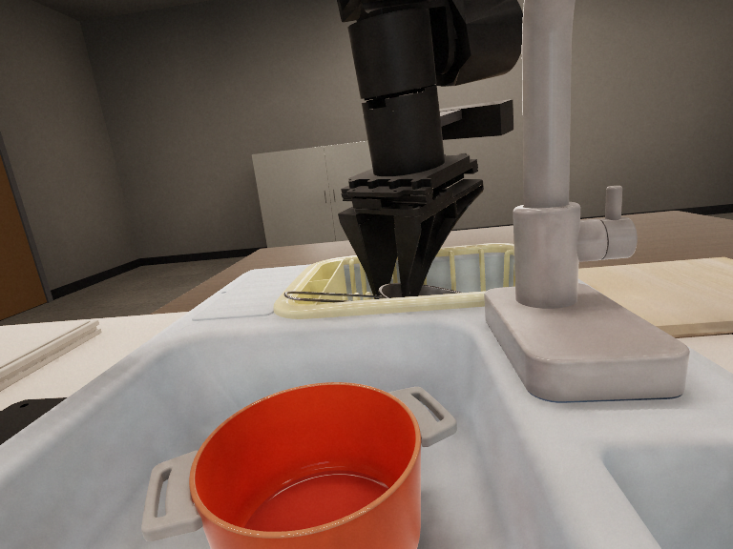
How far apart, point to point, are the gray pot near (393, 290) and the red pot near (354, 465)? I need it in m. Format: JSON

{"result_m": 0.156}

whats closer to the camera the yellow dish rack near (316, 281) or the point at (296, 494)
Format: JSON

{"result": "point at (296, 494)"}

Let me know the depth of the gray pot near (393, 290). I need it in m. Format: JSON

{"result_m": 0.335}

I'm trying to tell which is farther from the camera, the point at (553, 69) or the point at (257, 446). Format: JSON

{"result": "point at (257, 446)"}

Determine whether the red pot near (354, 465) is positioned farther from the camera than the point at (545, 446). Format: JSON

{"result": true}

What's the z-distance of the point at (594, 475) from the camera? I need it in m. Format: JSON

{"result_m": 0.108}

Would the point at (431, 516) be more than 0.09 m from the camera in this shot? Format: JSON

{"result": true}

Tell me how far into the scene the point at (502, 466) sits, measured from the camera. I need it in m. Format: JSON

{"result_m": 0.157}

